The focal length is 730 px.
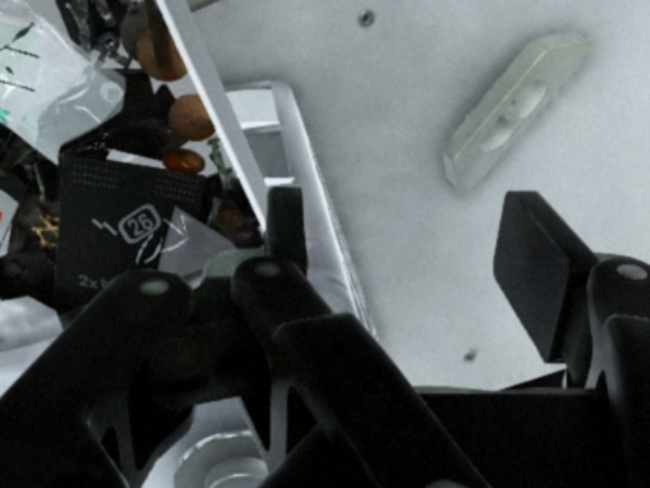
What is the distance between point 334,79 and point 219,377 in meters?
0.259

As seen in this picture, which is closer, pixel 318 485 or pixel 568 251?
pixel 318 485

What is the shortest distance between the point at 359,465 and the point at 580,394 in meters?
0.037

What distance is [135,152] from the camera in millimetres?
234

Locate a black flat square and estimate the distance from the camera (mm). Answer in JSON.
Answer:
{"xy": [119, 207], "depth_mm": 233}

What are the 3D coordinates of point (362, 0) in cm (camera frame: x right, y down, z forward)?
(1.7, -11.1, 33.8)

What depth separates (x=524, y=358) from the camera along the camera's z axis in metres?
0.470

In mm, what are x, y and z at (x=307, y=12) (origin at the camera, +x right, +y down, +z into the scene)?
(-8, -106, 337)

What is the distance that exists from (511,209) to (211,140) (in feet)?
0.336

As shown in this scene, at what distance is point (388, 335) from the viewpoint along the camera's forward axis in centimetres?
44.5

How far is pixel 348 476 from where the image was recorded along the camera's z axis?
8.3 cm

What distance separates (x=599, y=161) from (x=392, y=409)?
0.352 metres

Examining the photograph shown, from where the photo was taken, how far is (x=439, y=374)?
46.8 centimetres

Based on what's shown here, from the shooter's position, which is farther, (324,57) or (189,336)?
(324,57)

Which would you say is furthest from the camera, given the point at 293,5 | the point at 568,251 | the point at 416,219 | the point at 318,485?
the point at 416,219

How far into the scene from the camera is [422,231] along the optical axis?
40.9 centimetres

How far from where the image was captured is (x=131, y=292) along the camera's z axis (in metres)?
0.112

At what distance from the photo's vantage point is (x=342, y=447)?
0.083m
